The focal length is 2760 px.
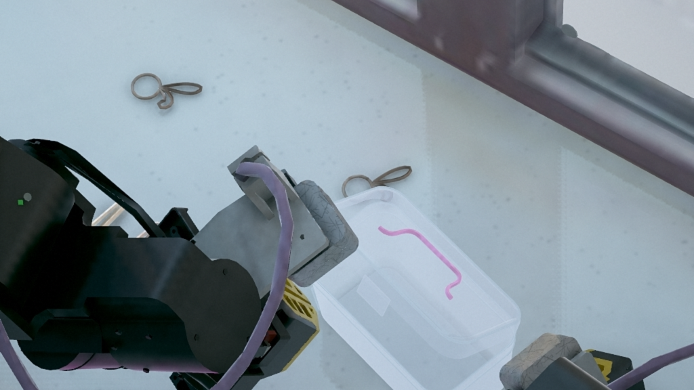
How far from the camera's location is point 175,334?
134.2 centimetres

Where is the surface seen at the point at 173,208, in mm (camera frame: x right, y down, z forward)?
(-94, 7, 1491)

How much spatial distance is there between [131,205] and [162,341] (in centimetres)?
7.7

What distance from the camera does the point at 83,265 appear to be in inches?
54.02

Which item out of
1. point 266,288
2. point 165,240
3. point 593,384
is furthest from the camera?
point 266,288

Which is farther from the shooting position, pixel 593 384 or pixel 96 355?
pixel 96 355

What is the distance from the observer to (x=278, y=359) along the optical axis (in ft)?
4.978

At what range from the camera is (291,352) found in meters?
1.519

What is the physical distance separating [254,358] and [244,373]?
13 mm

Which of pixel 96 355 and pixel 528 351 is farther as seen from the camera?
pixel 528 351

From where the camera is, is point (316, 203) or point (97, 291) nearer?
point (97, 291)

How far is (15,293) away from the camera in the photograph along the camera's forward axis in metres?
1.348

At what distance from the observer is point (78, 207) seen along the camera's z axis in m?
1.397

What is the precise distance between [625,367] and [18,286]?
38.4cm

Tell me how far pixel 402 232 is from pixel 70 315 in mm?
278

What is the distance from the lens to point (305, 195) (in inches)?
57.43

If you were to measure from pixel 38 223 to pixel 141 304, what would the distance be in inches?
2.69

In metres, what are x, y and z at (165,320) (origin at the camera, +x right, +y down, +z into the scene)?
(-0.088, 0.061, 1.343)

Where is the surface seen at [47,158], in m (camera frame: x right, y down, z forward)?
(-0.150, -0.018, 1.383)

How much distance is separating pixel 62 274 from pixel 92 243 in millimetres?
22

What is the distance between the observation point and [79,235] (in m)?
1.389

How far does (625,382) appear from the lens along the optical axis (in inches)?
56.21

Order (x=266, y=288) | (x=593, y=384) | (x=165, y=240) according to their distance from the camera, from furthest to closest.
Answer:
1. (x=266, y=288)
2. (x=165, y=240)
3. (x=593, y=384)
